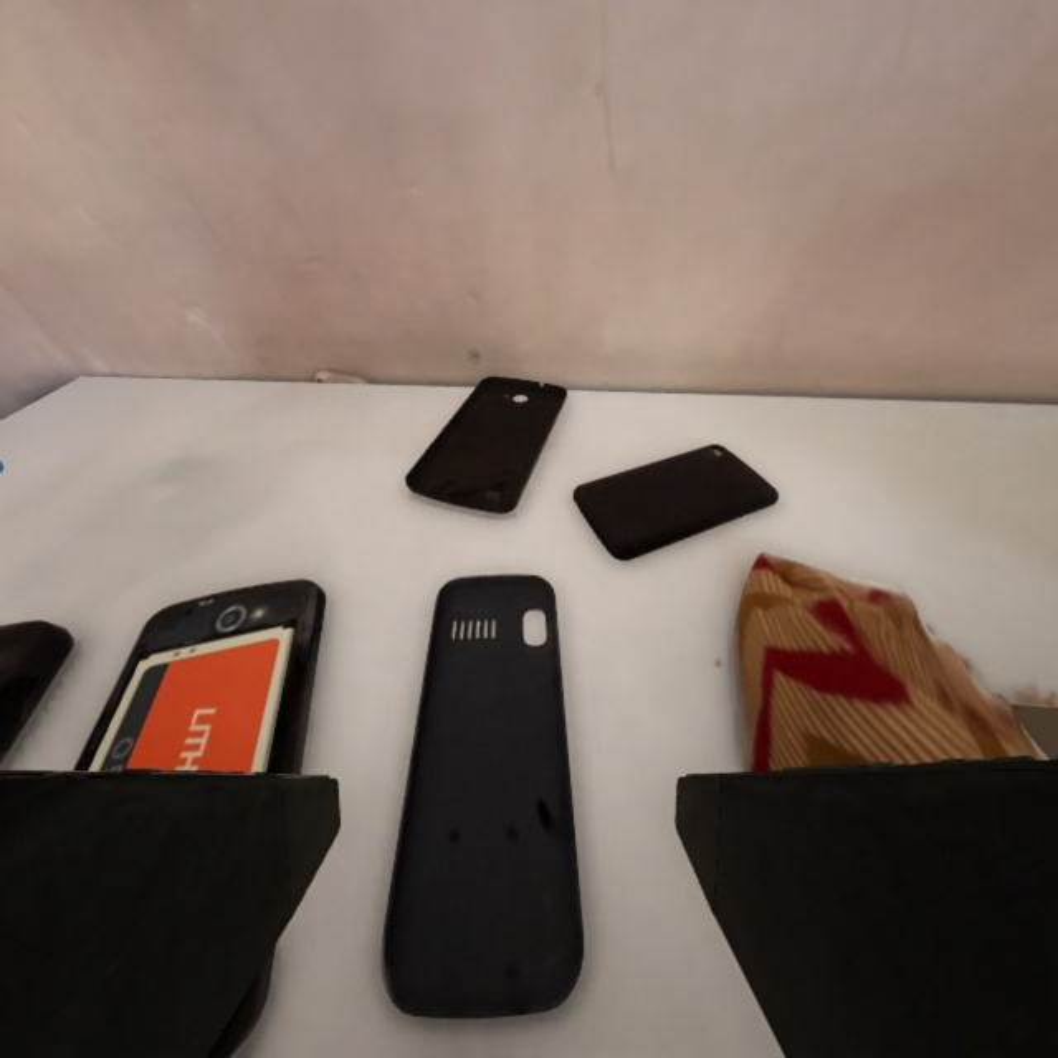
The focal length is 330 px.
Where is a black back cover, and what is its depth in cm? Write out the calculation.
Position in the image: (501, 789)
Edges: (405, 795), (571, 795)
Span in the image = 571 - 405 = 166 px
Actual span ≈ 5.3 cm
Distance = focal length · actual span / span in the image = 330 · 5.3 / 166 = 10.5 cm
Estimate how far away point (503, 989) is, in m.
0.082
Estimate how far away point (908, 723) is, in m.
0.082
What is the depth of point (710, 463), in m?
0.196
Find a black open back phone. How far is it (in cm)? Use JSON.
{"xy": [209, 625], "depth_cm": 13.3}
